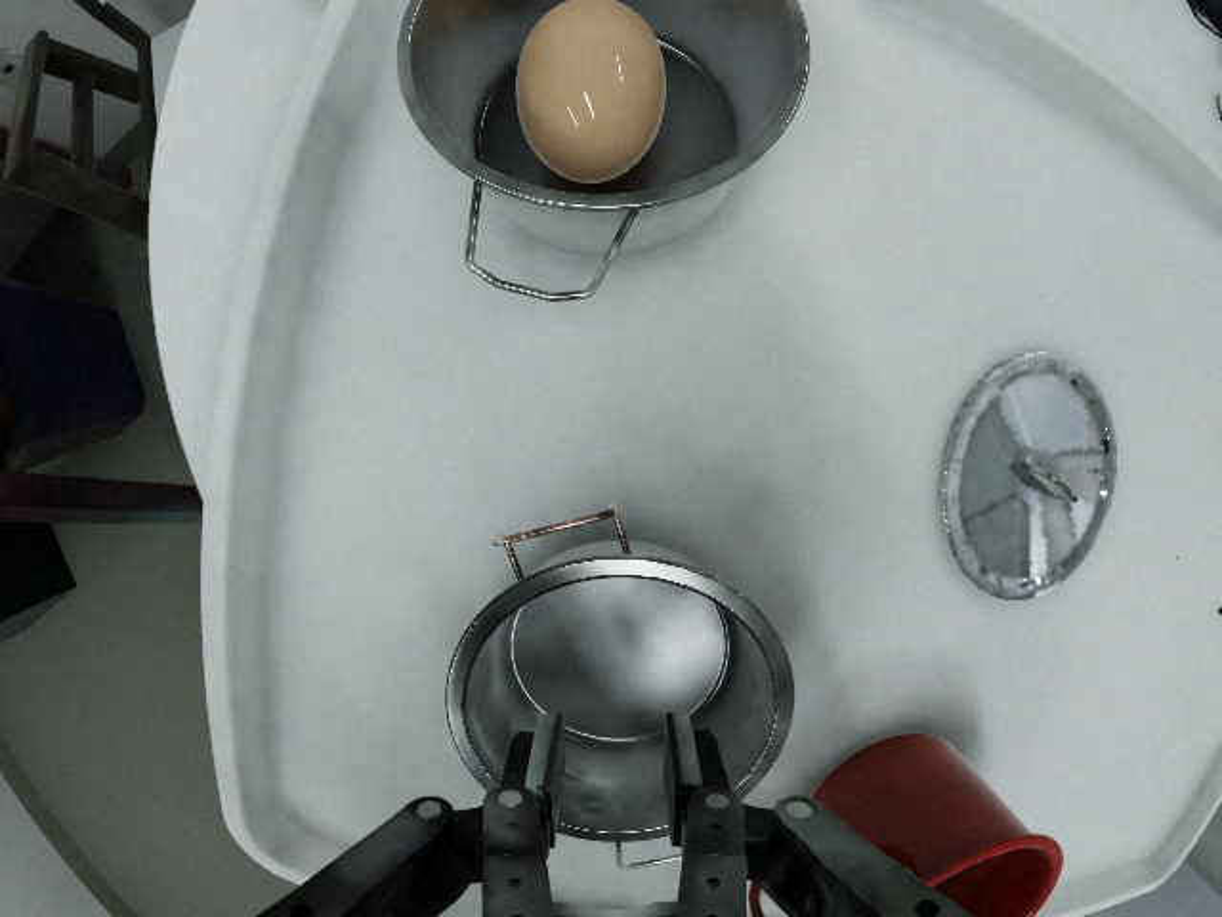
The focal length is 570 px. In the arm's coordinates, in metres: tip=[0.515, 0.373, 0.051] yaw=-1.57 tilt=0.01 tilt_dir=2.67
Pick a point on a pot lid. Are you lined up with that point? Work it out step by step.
Pot lid: at (1045, 491)
Spot straight below the gripper: (612, 669)
Gap right in the image ≈ 0.174 m
Gap up in the image ≈ 0.062 m
Image right, in the arm's axes = (cos(yaw), sin(yaw)) = (cos(-1.57), sin(-1.57)) = (0.001, -1.000)
Image up, in the arm's axes = (-sin(yaw), cos(yaw)) = (1.000, 0.001)
Move = gap right * image right + gap up * image up = 0.174 * (0.001, -1.000) + 0.062 * (1.000, 0.001) = (0.062, -0.174) m
New position = tip + move = (0.515, 0.373) + (0.062, -0.174) = (0.577, 0.199) m
Length of the move = sqrt(0.062^2 + (-0.174)^2) = 0.185 m
Lined up (within 0.02 m)? 0.185 >= 0.02, so no
